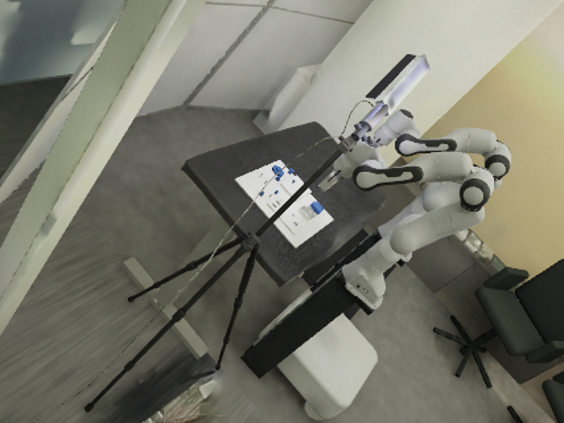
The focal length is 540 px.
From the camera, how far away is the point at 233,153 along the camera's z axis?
236.7cm

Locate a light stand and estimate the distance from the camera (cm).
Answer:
[402,86], 189.9 cm

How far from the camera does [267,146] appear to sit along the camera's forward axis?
8.490 ft

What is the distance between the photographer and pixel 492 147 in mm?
2277

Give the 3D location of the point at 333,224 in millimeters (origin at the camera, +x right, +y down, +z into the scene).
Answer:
(241, 59, 2502)

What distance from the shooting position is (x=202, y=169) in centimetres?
216.5

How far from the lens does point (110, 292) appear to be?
2450 millimetres

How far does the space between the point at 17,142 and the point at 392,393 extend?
97.27 inches

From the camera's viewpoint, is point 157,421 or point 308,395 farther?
point 308,395

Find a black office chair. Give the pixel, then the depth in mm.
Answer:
(493, 309), 3534 mm

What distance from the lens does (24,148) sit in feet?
5.741

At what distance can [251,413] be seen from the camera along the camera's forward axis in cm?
249.3

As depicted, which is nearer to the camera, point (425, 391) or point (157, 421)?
point (157, 421)

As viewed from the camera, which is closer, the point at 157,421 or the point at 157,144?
the point at 157,421

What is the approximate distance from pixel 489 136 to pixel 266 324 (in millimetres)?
1489

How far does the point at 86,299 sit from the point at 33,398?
487 mm

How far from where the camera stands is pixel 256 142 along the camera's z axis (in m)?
2.551

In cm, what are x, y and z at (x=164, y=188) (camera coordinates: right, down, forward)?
(-67.6, -13.3, 310.7)

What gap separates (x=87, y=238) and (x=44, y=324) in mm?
509
